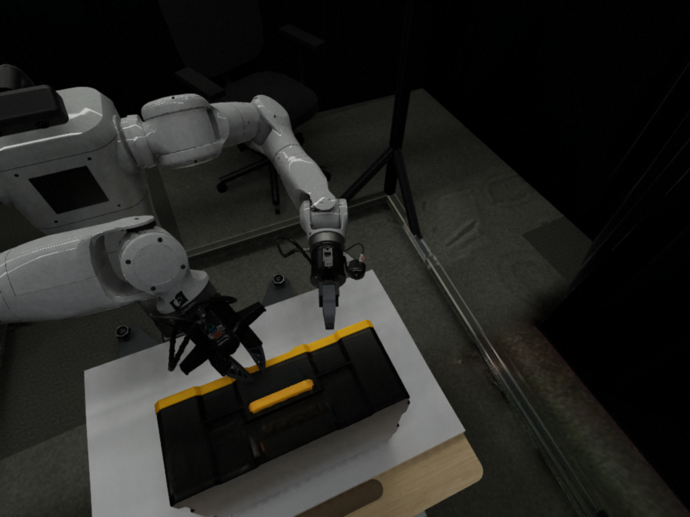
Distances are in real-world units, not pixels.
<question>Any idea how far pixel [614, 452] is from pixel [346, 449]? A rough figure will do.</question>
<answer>The vector from pixel [614, 452] to pixel [346, 449] has a length of 1.41 m.</answer>
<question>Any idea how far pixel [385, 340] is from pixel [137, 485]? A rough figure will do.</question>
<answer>The vector from pixel [385, 340] to pixel [137, 485] has a length of 0.64 m.</answer>
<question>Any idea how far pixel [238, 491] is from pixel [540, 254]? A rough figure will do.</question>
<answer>The vector from pixel [238, 491] to pixel [540, 254] has a length of 2.01 m.</answer>
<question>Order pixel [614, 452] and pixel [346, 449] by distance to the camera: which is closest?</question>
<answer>From the camera's viewpoint, the closer of pixel [614, 452] and pixel [346, 449] is pixel [346, 449].</answer>
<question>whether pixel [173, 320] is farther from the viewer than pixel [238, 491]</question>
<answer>No</answer>
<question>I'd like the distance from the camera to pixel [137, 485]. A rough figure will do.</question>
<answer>From the viewpoint of this photo, pixel [137, 485] is 0.84 m away.</answer>
